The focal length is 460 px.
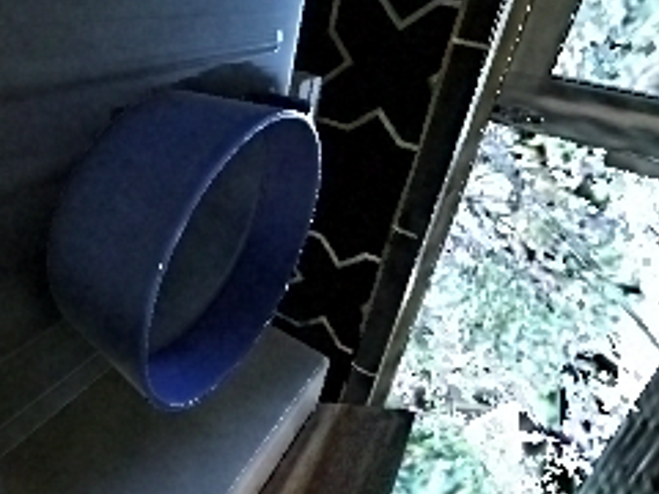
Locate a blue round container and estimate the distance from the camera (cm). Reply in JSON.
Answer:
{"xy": [155, 262], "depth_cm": 11.0}

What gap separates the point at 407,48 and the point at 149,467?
32.7 cm

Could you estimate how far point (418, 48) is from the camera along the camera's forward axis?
0.346m

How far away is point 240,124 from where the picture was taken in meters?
0.125

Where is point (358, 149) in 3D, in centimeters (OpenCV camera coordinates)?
(1.9, -8.6, 39.7)

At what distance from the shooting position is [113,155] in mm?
122

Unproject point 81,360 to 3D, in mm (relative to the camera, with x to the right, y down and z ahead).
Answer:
(-99, 44, 174)

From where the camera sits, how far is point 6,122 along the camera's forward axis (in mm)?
102

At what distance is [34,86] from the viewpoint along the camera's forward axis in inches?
4.07

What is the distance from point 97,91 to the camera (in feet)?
0.411

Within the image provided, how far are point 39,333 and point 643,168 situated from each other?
41.1cm

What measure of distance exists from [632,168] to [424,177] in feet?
0.478

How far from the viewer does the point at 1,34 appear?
9.0cm

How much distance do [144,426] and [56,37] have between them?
25.0 centimetres

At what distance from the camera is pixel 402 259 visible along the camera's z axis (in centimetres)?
42.3
